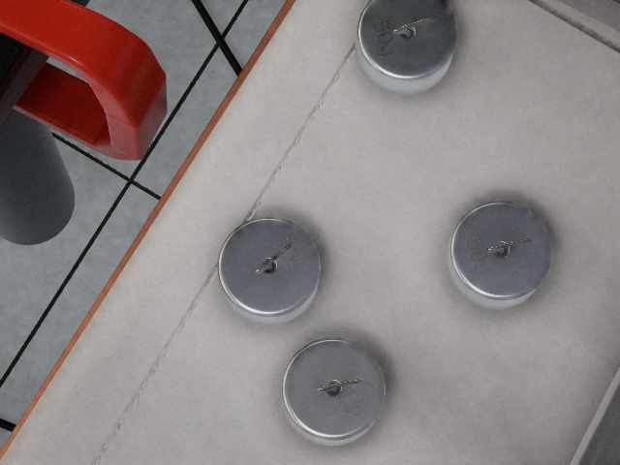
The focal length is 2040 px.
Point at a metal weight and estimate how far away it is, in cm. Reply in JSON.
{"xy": [393, 53], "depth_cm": 49.8}
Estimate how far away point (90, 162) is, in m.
1.48
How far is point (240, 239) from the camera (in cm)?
48.9
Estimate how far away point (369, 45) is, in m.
0.50
